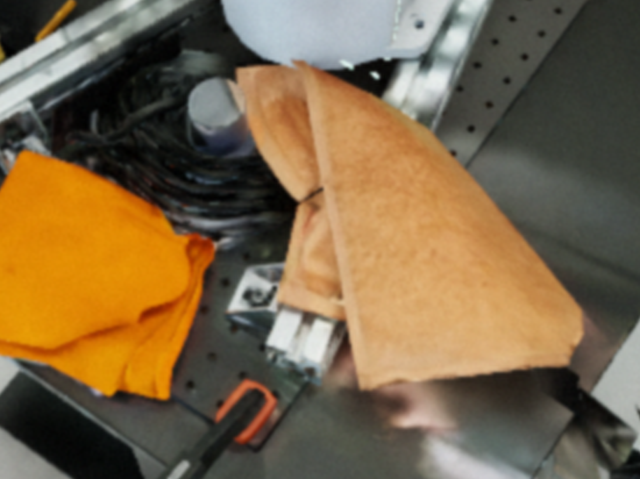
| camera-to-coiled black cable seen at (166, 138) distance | 102.3 cm |
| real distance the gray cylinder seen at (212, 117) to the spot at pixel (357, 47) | 11.4 cm |
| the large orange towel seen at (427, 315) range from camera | 95.4 cm |
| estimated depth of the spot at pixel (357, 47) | 103.1 cm |
